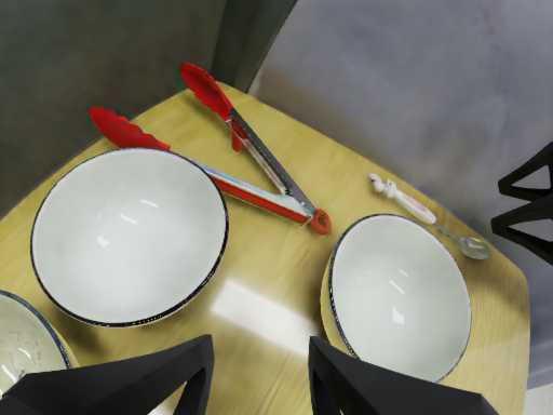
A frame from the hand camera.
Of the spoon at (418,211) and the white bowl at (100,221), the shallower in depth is the white bowl.
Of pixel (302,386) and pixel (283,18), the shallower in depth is pixel (302,386).
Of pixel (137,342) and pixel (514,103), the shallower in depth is pixel (137,342).
